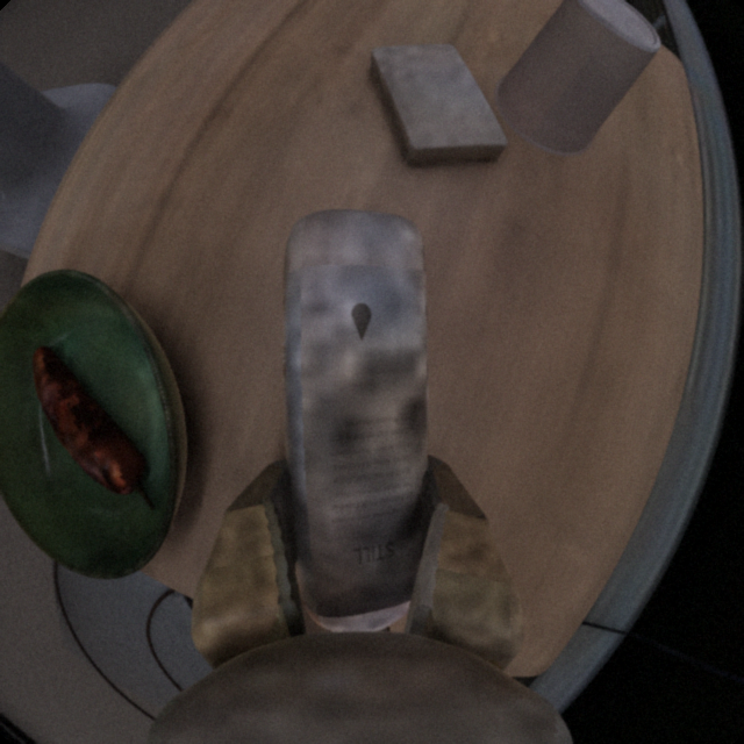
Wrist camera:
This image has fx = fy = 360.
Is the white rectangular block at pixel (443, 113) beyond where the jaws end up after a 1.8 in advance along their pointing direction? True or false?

True

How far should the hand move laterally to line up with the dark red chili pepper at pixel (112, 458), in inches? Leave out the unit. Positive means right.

-6.1

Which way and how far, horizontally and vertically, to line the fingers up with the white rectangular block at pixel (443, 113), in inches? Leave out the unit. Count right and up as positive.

[+2.2, +7.7]

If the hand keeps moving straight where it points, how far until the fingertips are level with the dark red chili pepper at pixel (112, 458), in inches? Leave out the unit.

0.5

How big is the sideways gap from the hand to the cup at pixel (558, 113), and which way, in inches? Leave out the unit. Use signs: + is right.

+5.4

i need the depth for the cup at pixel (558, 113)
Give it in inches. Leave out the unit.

7.1

